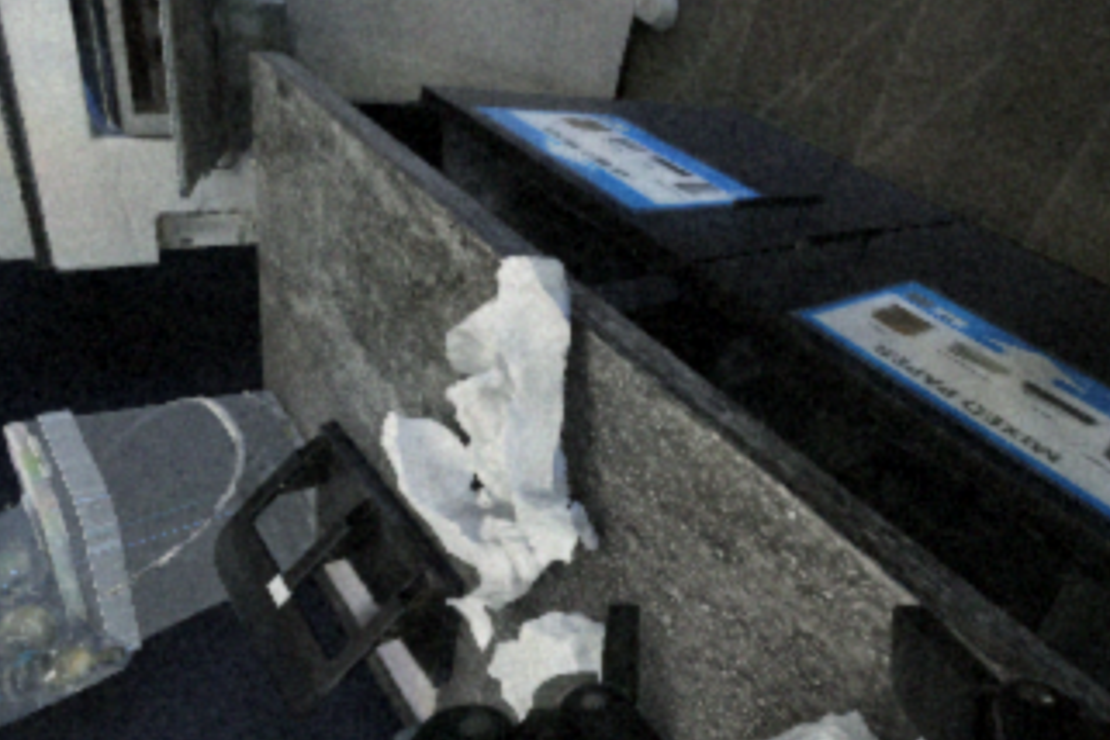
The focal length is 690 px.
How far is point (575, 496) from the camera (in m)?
0.467
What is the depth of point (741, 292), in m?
0.565
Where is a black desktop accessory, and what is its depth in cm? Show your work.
Position in the image: (295, 665)
Edge pixels: (257, 653), (418, 525)
Size in the image = sqrt((418 - 257)**2 + (653 - 525)**2) = 206 px
Real size ~ 18.5 cm
Depth = focal length * real size / size in the image = 690 * 18.5 / 206 = 62.0 cm
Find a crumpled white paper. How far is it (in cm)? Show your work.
Position in the image: (530, 333)
Edge pixels: (500, 270), (530, 545)
Size in the image = sqrt((530 - 500)**2 + (545 - 270)**2) = 277 px
Real size ~ 16.7 cm
Depth = focal length * real size / size in the image = 690 * 16.7 / 277 = 41.6 cm
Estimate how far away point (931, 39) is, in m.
1.051
